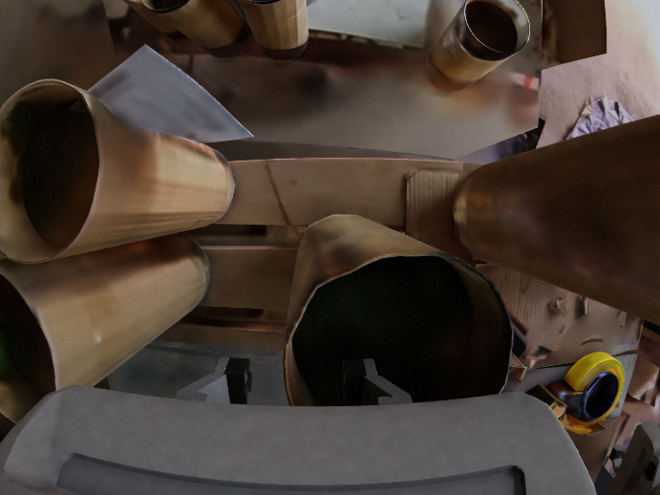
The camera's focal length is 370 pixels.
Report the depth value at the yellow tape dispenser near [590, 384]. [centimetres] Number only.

44.6

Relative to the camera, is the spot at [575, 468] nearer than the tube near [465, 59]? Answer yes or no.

Yes

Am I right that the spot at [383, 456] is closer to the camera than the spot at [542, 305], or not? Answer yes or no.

Yes

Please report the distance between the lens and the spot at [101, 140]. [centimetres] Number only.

16.9

